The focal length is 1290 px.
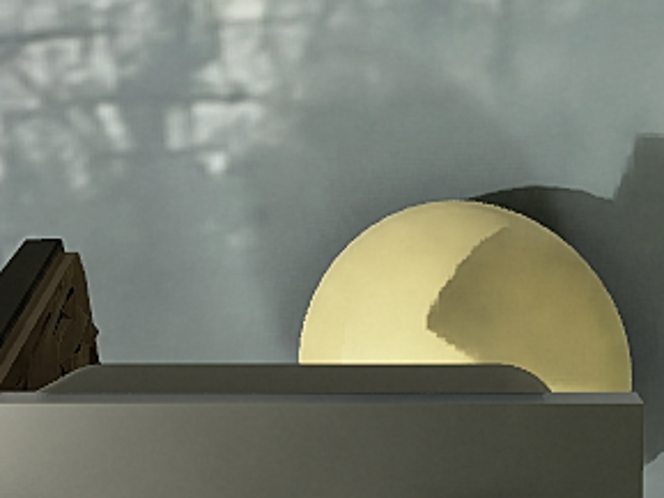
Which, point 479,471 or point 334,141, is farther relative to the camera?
point 334,141

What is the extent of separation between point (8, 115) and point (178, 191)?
1.40 inches

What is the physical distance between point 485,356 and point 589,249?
4.8 cm

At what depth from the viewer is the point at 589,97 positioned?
0.241 m

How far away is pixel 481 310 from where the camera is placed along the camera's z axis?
20.5 centimetres

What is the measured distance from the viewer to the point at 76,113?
253 mm

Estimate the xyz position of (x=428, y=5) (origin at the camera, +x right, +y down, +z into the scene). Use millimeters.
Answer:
(18, -46, 245)

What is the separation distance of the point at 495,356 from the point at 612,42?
0.239 ft

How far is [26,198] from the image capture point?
254mm

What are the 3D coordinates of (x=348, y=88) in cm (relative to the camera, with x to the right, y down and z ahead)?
(0.3, -3.1, 24.7)

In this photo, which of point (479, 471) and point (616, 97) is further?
point (616, 97)

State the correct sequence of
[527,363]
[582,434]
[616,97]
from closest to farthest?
1. [582,434]
2. [527,363]
3. [616,97]

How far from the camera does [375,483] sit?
0.137 feet

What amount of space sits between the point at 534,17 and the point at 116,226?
8.9cm

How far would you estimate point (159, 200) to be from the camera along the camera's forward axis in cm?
25.1

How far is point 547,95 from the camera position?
0.242m

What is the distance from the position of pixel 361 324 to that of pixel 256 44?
2.60 inches

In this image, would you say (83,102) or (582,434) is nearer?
(582,434)

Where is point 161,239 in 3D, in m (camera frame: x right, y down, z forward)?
(-0.032, -0.002, 0.251)

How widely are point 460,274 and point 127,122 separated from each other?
7.9cm

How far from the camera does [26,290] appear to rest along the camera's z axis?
0.447 ft

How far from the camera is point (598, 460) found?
4.1cm

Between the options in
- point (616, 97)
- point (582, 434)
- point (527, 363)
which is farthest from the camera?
point (616, 97)
